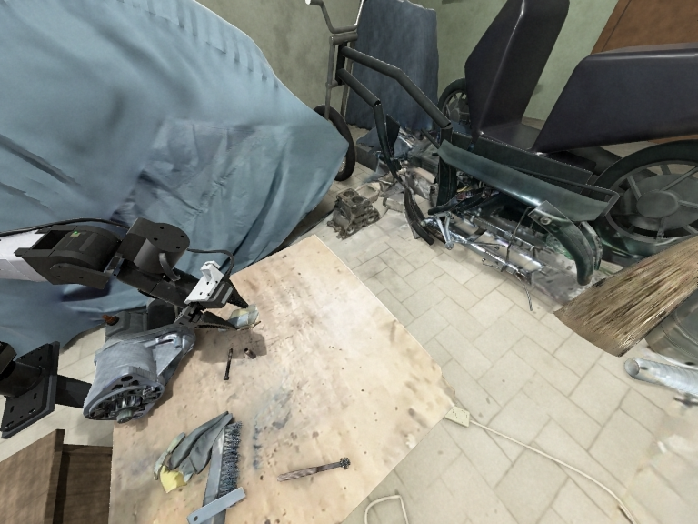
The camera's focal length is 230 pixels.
Looking at this photo, what's the depth of the engine block seen at column 350, row 211? (in centimeters)
143.3
Depth estimate for the straw broom seen at column 642, row 309, please. (in centimeters)
80.3
Verify: the spot at column 569, row 478 has smaller depth from the camera than the large grey wire brush seen at column 222, row 462.
Nope
The grey metal starter motor seen at column 129, row 350 or the off-white cord seen at column 452, row 416: which one is farther away from the camera?
off-white cord
